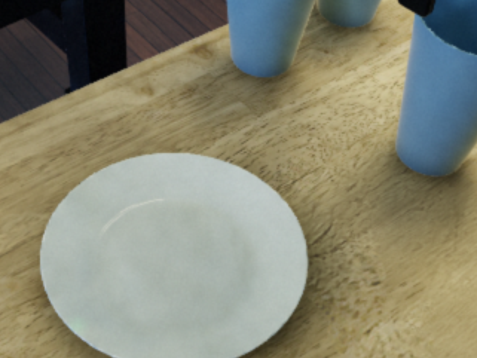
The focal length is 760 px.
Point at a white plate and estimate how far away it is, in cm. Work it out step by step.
Location: (180, 256)
Endpoints: (40, 261), (307, 261)
Size in the image = 307 - 40 = 267 px
Real size: about 17.1 cm
Depth = focal length * real size / size in the image = 760 * 17.1 / 267 = 48.7 cm
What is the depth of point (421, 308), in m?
0.499
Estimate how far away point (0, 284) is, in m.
0.487
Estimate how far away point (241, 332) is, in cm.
46.4
